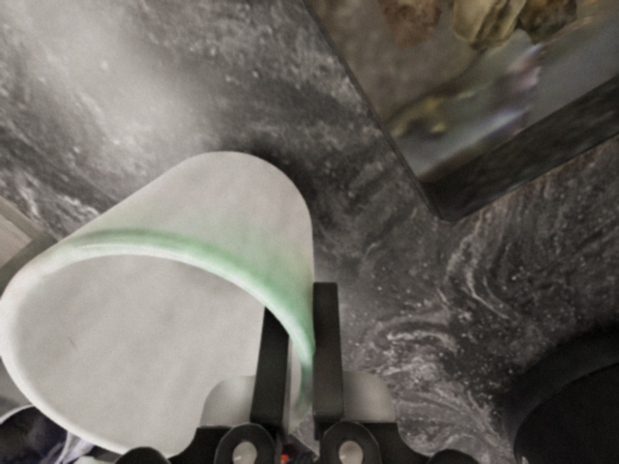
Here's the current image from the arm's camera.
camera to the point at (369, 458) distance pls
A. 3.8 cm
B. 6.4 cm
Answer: B
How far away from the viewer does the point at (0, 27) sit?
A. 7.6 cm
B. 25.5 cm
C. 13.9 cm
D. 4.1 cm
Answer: C
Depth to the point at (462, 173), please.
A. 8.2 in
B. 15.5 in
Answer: A
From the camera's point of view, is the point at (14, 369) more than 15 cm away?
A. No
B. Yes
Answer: A
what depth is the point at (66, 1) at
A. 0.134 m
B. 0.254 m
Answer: A
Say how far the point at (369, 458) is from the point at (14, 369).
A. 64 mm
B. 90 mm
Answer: B
